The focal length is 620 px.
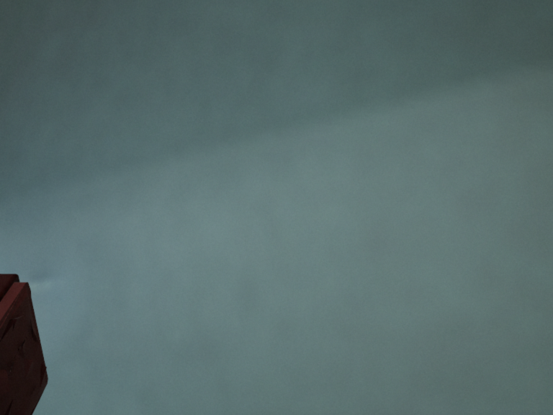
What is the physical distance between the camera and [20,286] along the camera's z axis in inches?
3.87

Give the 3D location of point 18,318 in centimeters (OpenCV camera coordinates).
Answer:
(-3.9, 1.7, 9.4)

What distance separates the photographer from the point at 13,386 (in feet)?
0.31

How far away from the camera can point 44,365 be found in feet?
0.34

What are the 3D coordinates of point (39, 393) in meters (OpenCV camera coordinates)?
(-0.040, 0.031, 0.105)

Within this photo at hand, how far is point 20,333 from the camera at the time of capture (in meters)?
0.10

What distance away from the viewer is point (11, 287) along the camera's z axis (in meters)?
0.10

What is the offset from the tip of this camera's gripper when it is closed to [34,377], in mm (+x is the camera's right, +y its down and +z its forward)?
(-47, 7, -3)

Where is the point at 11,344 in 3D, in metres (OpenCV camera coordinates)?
(-0.040, 0.021, 0.093)

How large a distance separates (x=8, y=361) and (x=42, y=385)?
0.049 feet

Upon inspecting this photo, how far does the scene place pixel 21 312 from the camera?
97 millimetres

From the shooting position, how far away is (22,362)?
9.7cm

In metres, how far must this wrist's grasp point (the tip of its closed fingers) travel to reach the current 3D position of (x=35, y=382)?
0.05

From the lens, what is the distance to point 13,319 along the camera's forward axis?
93 mm

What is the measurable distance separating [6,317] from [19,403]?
0.01 meters

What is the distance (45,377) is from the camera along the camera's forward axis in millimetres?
107
